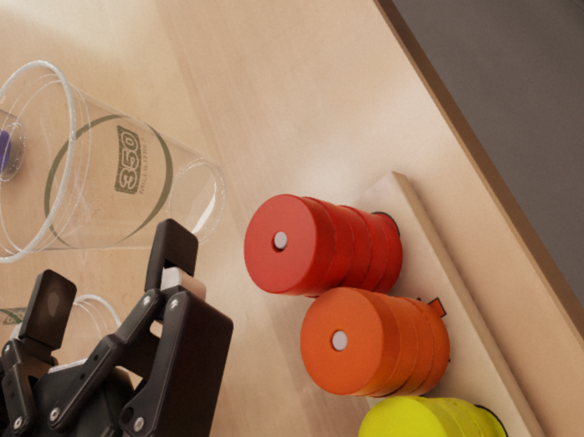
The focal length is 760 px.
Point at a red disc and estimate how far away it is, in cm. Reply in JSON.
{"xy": [304, 242], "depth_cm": 26.9}
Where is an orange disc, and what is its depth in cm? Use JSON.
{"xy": [421, 373], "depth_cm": 26.8}
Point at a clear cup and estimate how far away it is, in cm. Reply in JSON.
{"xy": [133, 174], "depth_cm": 34.5}
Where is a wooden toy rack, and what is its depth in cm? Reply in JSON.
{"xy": [473, 372], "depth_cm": 27.0}
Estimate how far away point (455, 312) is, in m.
0.279
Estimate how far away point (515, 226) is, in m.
0.282
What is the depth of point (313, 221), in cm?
26.8
